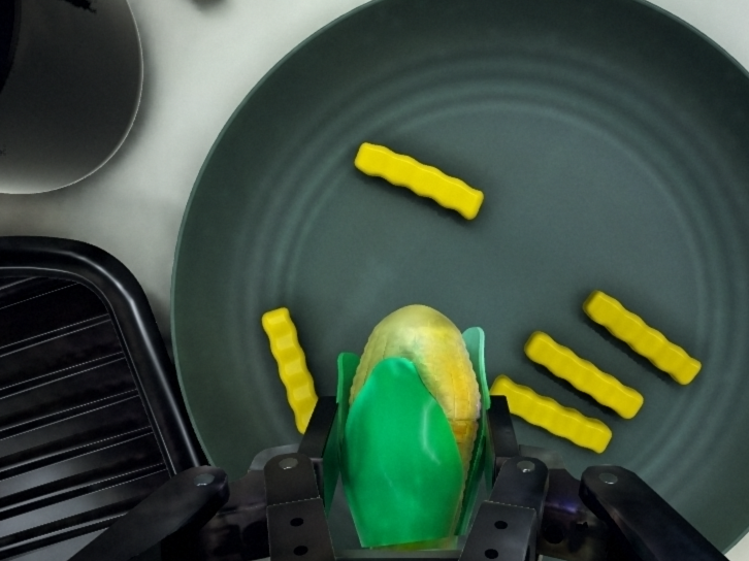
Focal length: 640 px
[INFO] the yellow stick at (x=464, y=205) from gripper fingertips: 9 centimetres
